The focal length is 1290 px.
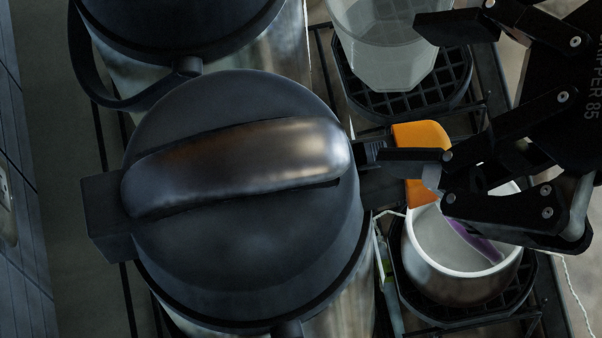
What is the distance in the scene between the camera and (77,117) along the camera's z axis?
1.139 meters

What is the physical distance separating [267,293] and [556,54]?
0.755 feet

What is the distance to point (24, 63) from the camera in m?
1.160

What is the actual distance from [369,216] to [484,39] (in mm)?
185

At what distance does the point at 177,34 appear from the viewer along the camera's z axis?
2.563 ft

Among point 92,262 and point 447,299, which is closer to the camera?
point 447,299

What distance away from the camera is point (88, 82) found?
88.9 cm

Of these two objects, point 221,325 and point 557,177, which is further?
point 221,325

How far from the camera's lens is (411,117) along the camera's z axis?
1.001 meters

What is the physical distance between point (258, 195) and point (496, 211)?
0.185 meters

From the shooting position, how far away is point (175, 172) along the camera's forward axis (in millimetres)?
670

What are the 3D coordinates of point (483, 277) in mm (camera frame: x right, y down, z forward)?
(121, 72, 859)

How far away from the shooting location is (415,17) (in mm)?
606

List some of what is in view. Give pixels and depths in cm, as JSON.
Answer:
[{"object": "string", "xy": [565, 270], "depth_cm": 95.2}, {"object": "drip tray", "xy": [377, 117], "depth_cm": 100.0}]

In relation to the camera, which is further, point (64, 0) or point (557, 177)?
point (64, 0)

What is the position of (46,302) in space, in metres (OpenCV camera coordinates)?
(-0.207, 0.109, 1.055)

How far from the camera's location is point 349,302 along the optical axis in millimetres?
801

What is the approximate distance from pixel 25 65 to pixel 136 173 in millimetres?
514
